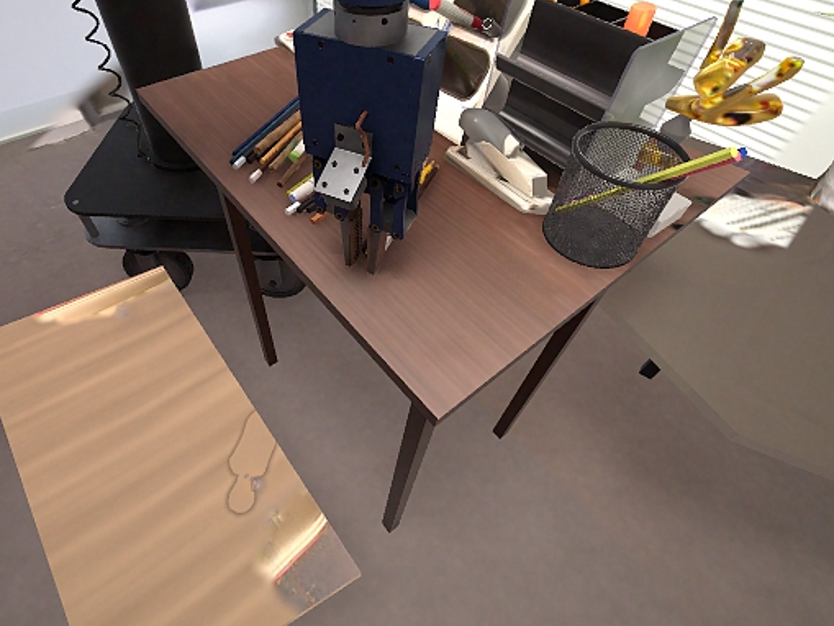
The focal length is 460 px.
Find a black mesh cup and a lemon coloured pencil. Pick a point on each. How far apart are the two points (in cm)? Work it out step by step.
Black mesh cup: pixel (589, 254), depth ≈ 40.7 cm
Lemon coloured pencil: pixel (711, 158), depth ≈ 30.4 cm
Offset across the image ≈ 6.1 cm
Depth offset = 40.7 − 30.4 = 10.3 cm
Straight-line distance = √(offset across the image² + depth offset²) = √(6.1² + 10.3²) = 12.0 cm
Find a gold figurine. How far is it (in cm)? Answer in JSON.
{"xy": [725, 99], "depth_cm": 35.2}
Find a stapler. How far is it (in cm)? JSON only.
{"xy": [485, 153], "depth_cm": 47.6}
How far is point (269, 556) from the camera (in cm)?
50.4
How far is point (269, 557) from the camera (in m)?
0.50
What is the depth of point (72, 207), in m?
0.97
